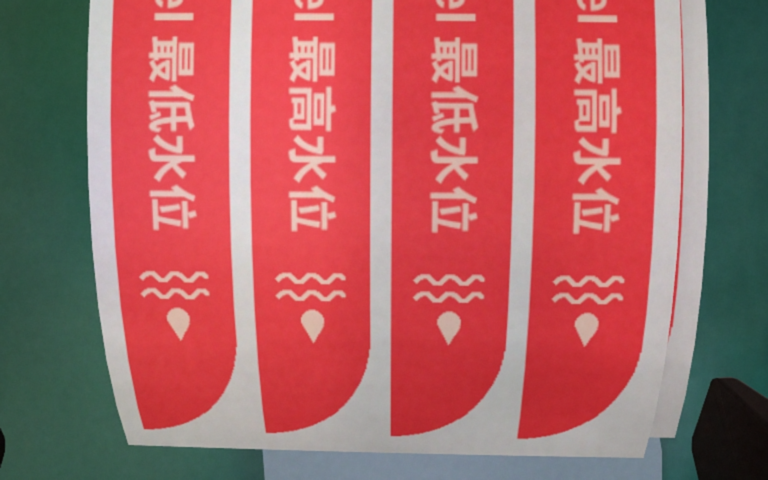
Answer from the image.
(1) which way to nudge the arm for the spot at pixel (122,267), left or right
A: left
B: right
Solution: A
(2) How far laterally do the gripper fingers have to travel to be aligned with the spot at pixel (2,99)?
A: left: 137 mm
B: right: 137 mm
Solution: A
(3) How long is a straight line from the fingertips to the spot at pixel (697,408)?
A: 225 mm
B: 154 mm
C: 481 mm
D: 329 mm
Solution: A
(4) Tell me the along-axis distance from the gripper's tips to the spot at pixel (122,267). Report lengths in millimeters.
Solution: 8 mm
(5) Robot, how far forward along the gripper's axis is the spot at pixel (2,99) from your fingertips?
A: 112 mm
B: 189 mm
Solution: B
